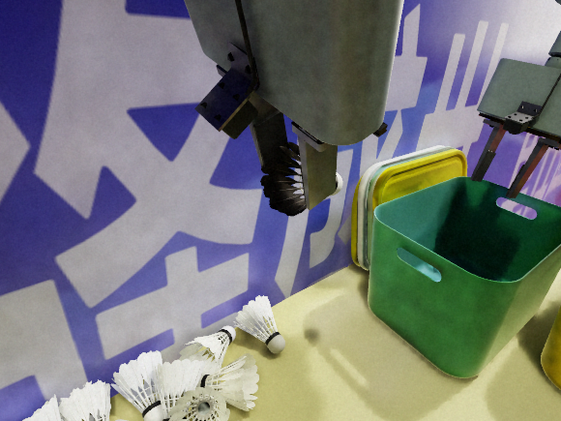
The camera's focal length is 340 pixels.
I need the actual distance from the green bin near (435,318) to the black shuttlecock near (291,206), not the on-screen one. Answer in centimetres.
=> around 30.7 centimetres
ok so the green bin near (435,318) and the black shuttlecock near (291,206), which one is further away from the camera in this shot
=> the green bin
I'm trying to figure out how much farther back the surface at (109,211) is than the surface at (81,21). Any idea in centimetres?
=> around 8.8 centimetres
